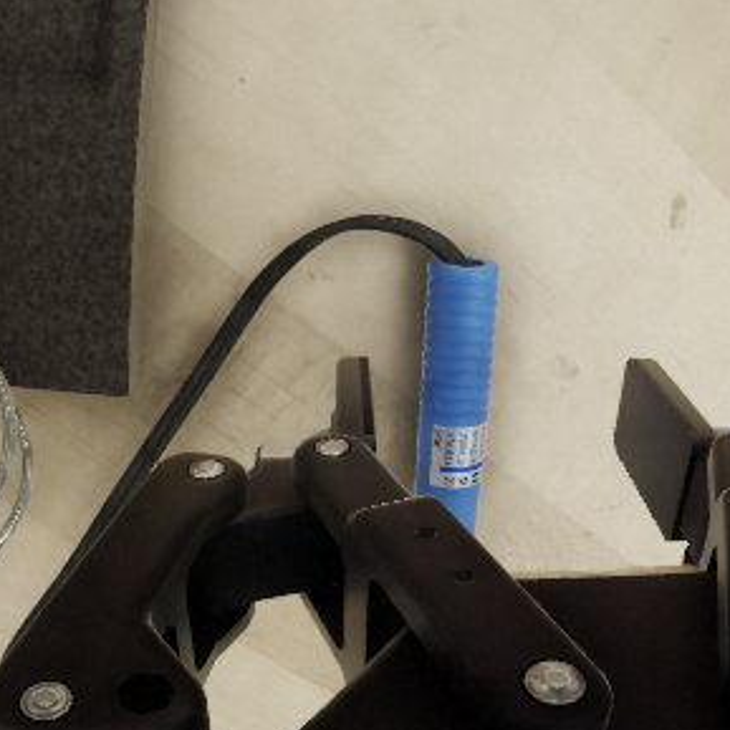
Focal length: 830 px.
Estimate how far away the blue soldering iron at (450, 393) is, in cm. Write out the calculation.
Actual size ≈ 1.7 cm
Opposite edges: (419, 392), (489, 396)
Apparent size = sqrt((489 - 419)^2 + (396 - 392)^2) = 70 px
Depth = focal length * actual size / apparent size = 830 * 1.7 / 70 = 20.2 cm
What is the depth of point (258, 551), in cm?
11.8
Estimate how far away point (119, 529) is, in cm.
10.1
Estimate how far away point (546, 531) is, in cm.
22.9
